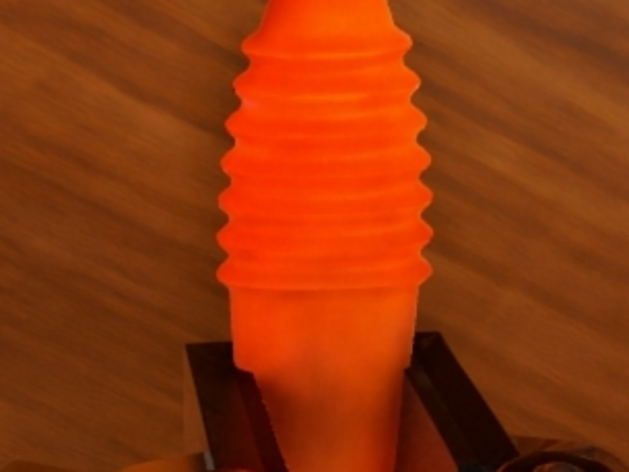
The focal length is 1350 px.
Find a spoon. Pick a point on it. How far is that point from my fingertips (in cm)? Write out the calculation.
Where the fingertips would meet: pixel (307, 408), depth ≈ 17.3 cm
Spoon: pixel (357, 170), depth ≈ 14.5 cm
Ahead = object depth - fingertip depth = 14.5 - 17.3 = -2.8 cm
Right of the fingertips ≈ 0.2 cm
Down from the fingertips ≈ -2.5 cm
Distance = √(ahead² + right² + down²) = √((-2.8)² + 0.2² + (-2.5)²) = 3.8 cm
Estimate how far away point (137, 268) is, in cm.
19.9
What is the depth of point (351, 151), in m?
0.14
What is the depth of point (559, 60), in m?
0.19
